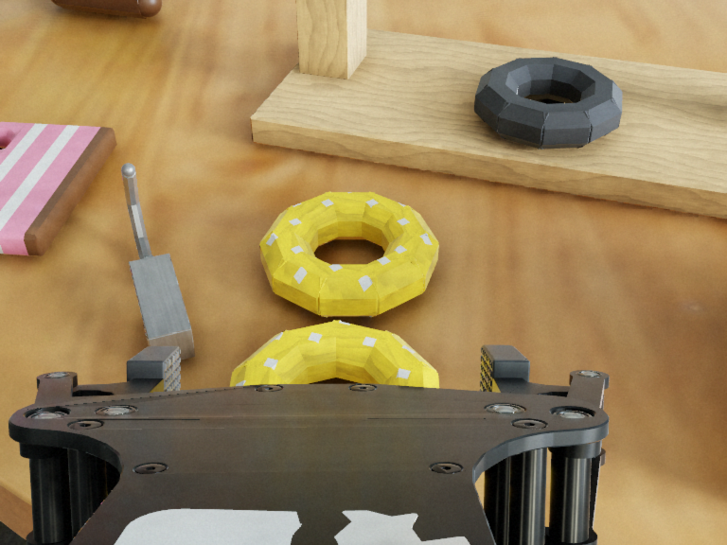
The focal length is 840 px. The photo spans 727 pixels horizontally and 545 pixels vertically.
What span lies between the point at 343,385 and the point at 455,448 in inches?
1.45

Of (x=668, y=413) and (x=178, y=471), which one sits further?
(x=668, y=413)

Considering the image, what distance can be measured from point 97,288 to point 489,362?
139 mm

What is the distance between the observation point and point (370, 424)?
0.12 metres

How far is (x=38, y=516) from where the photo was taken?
12.6cm

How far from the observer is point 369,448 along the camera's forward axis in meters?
0.11

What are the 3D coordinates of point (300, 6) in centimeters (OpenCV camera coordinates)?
(-2.5, -10.7, 33.8)

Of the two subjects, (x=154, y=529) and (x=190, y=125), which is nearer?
(x=154, y=529)

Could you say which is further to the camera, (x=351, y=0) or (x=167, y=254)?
(x=351, y=0)

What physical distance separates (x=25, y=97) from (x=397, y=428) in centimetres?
30.6

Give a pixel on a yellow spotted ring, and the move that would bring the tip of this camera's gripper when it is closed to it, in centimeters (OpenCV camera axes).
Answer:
(389, 231), offset (1.6, -3.9, 7.2)

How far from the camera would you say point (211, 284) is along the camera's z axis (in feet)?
0.87

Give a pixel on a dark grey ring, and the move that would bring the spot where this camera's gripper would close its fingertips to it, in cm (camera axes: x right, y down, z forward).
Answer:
[577,90], offset (9.0, -9.6, 12.7)

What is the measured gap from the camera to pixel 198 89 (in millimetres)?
372

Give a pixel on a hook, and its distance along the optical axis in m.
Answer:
(162, 330), 0.229 m

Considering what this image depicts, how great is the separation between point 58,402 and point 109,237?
0.16 metres

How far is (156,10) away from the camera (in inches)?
16.92

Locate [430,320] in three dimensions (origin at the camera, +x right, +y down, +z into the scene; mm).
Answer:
(20, 14, 253)

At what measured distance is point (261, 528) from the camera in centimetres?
8.5

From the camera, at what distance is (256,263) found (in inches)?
10.80
